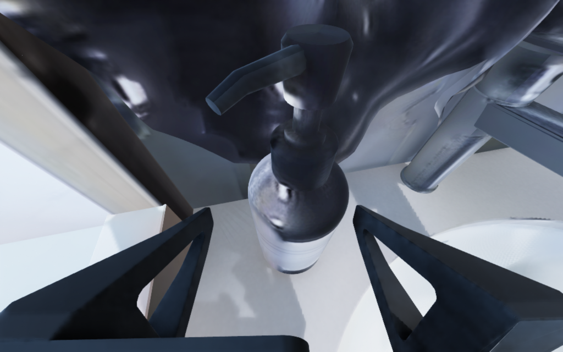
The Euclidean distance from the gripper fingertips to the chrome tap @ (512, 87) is 18.2 centimeters.
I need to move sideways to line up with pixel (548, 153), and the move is 16.9 centimeters right.
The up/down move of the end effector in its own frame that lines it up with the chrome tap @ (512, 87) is 6.8 centimeters up.
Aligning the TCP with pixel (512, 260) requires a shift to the right.
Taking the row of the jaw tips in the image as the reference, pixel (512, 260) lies below it.
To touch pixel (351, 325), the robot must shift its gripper 7.6 centimeters right, 16.7 centimeters down and 0.6 centimeters forward.
